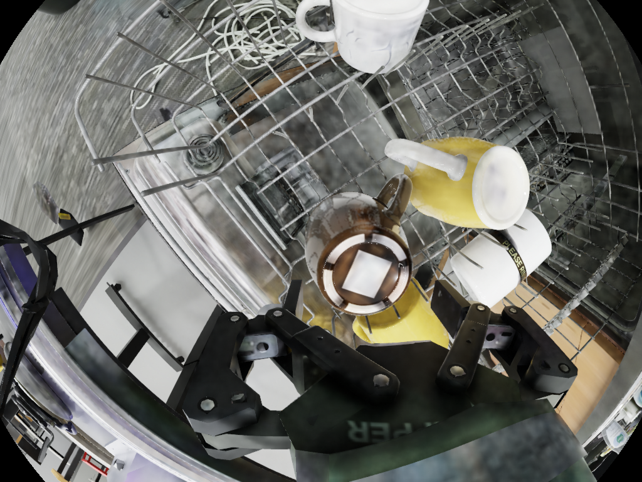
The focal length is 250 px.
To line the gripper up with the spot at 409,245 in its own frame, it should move 6.4 in to the right and 3.3 in down.
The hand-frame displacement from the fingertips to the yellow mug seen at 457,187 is 2.7 in to the right, 2.6 in up and 0.7 in forward.
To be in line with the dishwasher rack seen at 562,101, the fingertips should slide 12.8 in to the right.
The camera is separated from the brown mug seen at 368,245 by 6.7 in.
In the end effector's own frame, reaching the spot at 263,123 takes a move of 5.0 in to the left, 6.1 in up and 10.0 in forward.
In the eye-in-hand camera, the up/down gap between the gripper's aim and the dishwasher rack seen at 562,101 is 8.5 in up.
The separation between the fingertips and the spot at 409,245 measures 16.2 in.
